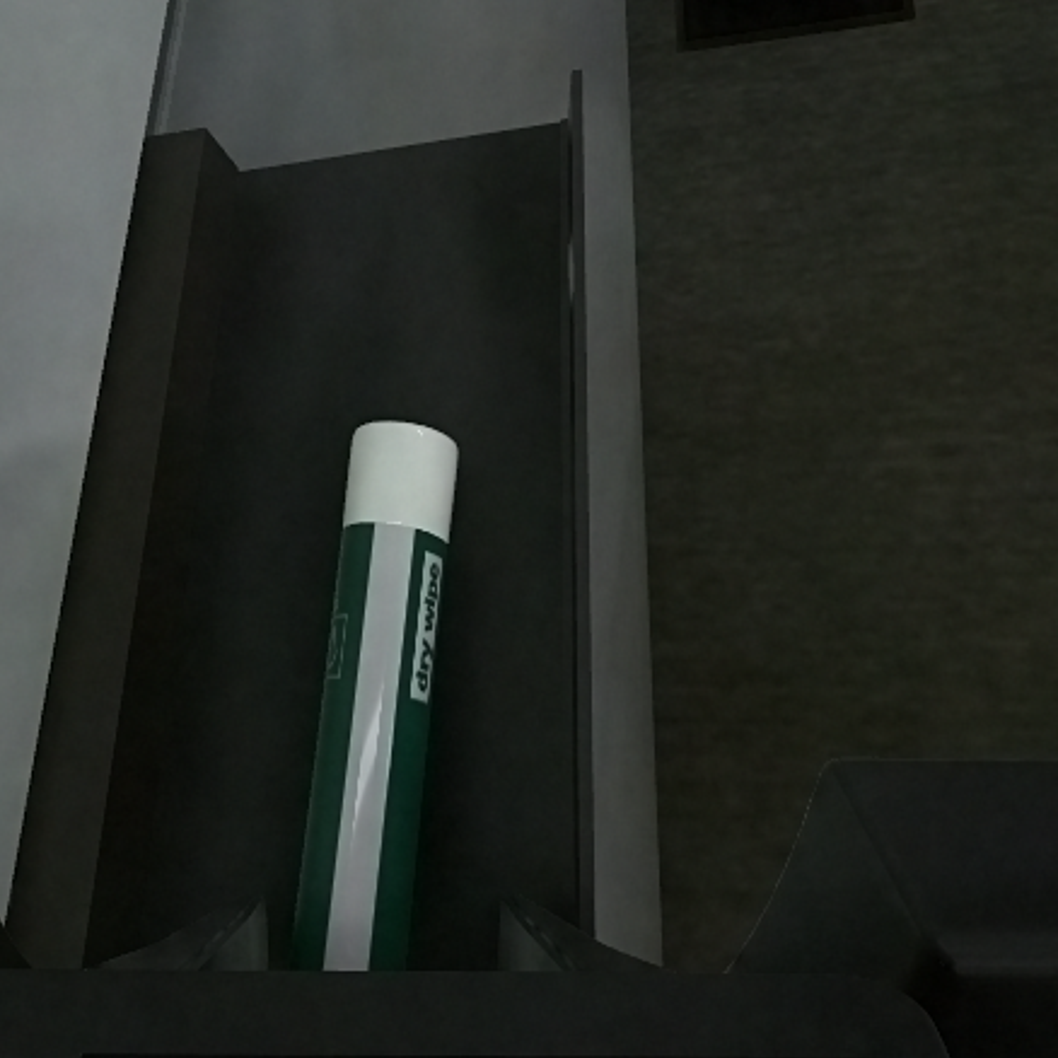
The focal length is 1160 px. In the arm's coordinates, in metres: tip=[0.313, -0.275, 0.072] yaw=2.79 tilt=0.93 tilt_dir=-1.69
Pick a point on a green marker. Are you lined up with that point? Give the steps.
Green marker: at (397, 544)
Going straight down, the gripper lands at: (403, 922)
Gap right in the picture ≈ 0.004 m
Gap up in the picture ≈ 0.049 m
Picture right, in the arm's axes = (cos(yaw), sin(yaw)) = (cos(2.79), sin(2.79)) = (-0.939, 0.344)
Picture up, in the arm's axes = (-sin(yaw), cos(yaw)) = (-0.344, -0.939)
Move = gap right × picture right + gap up × picture up = 0.004 × (-0.939, 0.344) + 0.049 × (-0.344, -0.939) = (-0.021, -0.045) m
Target = tip + move = (0.313, -0.275) + (-0.021, -0.045) = (0.292, -0.320) m
Length of the move = √((-0.021)² + (-0.045)²) = 0.050 m
Lined up (within 0.02 m)? 0.050 ≥ 0.02, so no
